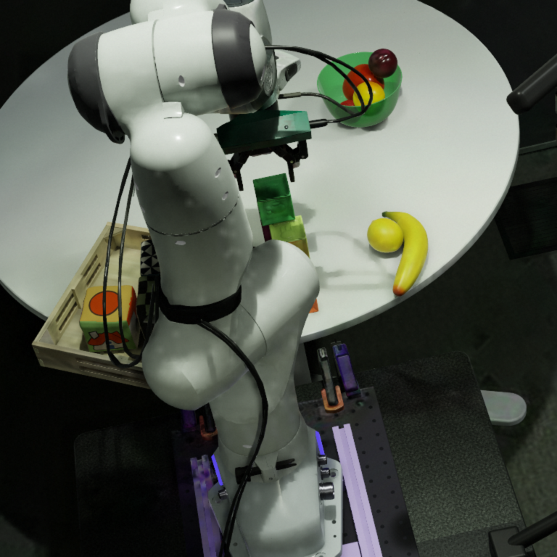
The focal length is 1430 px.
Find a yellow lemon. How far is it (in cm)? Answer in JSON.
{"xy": [389, 238], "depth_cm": 228.8}
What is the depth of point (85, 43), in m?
1.545
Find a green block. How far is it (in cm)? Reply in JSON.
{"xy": [268, 193], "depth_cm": 223.1}
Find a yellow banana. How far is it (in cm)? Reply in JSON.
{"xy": [412, 242], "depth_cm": 228.1}
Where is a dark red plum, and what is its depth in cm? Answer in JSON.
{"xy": [382, 59], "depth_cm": 249.6}
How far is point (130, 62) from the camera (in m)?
1.518
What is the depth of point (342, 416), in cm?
204.9
